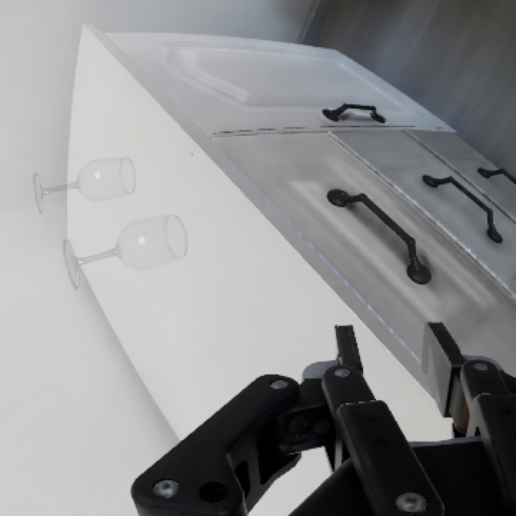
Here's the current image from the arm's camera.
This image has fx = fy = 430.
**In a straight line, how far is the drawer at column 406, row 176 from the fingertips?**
It's 44.1 cm.

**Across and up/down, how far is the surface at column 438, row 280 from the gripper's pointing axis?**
Go 9.2 cm to the right and 4.7 cm down.

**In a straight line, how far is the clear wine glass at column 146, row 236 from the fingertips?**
It's 33.6 cm.

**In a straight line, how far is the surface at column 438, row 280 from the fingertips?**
It's 26.2 cm.

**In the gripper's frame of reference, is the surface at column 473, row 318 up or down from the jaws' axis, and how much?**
For the arm to point straight at the surface at column 473, row 318, its up/down shift in the end effector's frame is 7.6 cm down.

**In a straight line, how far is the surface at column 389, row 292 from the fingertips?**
It's 20.8 cm.

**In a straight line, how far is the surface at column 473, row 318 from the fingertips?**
It's 25.9 cm.

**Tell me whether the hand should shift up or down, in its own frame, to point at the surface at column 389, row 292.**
The gripper should go down.

